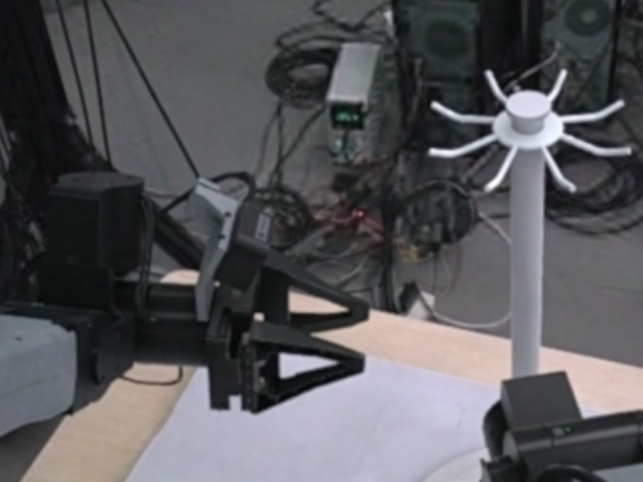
- Which sits in front relative to the camera, the white hook stand near (544, 127) or the spot at (453, 127)?
- The white hook stand near (544, 127).
- Which sits in front relative to the camera, the spot at (233, 45) or the spot at (319, 210)?
- The spot at (319, 210).
- Which sits in front relative to the camera, the spot at (293, 325) or the spot at (306, 143)?
- The spot at (293, 325).
- What's the z-distance of the spot at (602, 107) from the camera (feet)?
- 7.7 ft.
- I want to know how far the spot at (347, 279) is from the camera. (Unit: feet)
- 7.0 ft.
- Estimate the true distance between the spot at (293, 325) and the white hook stand near (544, 127). (Unit: feet)
- 0.9 ft.
- How far do you reckon the spot at (233, 45) is from the spot at (306, 143) (feet)?
- 1.4 ft.
